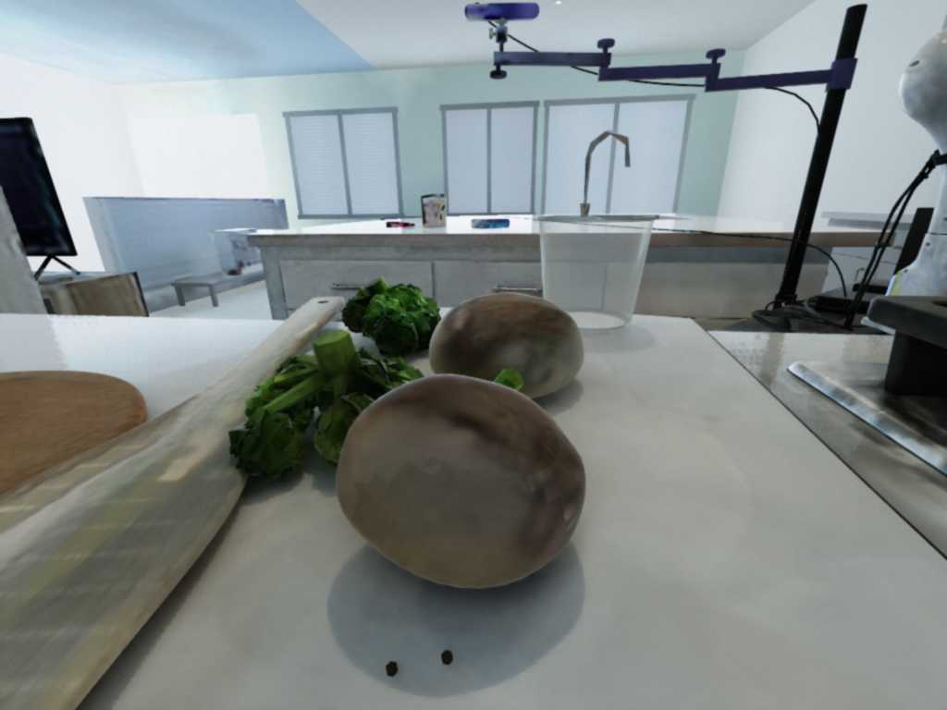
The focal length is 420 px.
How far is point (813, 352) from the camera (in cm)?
24.4
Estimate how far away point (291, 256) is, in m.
1.35
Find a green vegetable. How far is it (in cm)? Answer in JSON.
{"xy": [399, 319], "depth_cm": 21.0}
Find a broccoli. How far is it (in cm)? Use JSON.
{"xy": [339, 386], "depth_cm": 12.5}
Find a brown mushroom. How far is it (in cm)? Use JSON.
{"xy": [500, 520], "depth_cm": 7.1}
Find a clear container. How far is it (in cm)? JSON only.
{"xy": [584, 285], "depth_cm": 23.7}
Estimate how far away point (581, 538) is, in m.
0.10
